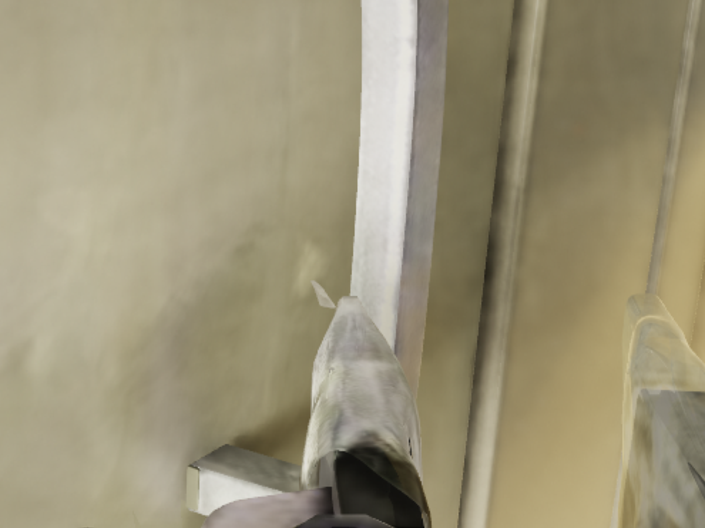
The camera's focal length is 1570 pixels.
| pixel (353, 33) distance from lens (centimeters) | 24.1 |
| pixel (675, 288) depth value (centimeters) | 40.2 |
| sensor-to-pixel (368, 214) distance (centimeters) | 20.1 |
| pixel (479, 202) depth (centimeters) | 29.6 |
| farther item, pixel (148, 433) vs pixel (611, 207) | pixel (611, 207) |
